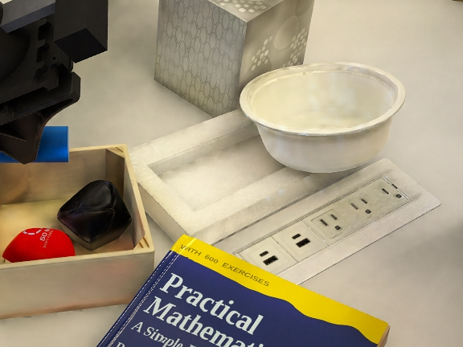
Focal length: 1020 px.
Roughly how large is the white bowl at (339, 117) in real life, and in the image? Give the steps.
True size ≈ 12.7 cm
Opposite edges: (248, 117), (392, 117)
Size in the image = 392 - 248 = 144 px
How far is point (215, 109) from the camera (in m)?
1.025
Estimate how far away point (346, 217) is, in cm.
94.1
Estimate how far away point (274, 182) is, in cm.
93.1
